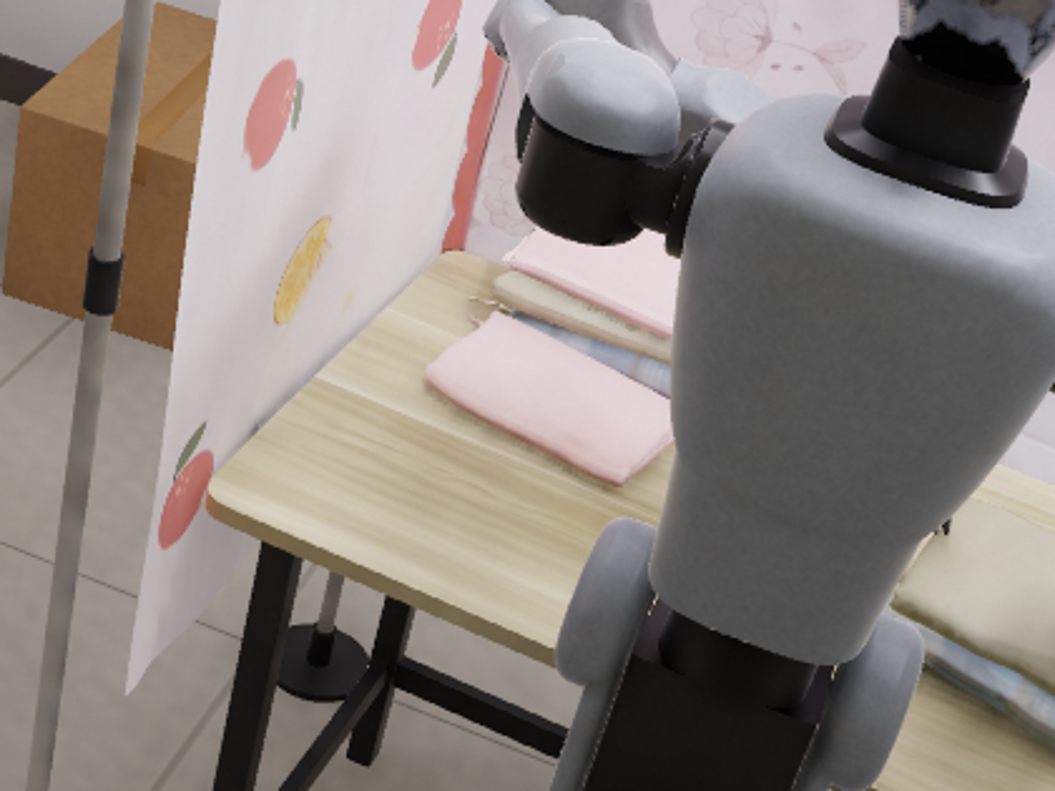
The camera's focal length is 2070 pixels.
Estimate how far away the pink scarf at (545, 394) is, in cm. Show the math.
True size ≈ 24.6 cm
Edge pixels: (452, 346), (660, 453)
Apparent size = √((660 - 452)² + (453 - 346)²) = 234 px
Distance = focal length × true size / apparent size = 2070 × 24.6 / 234 = 217.6 cm
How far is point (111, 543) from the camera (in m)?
3.020
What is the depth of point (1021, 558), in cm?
196.8
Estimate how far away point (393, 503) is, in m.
1.983
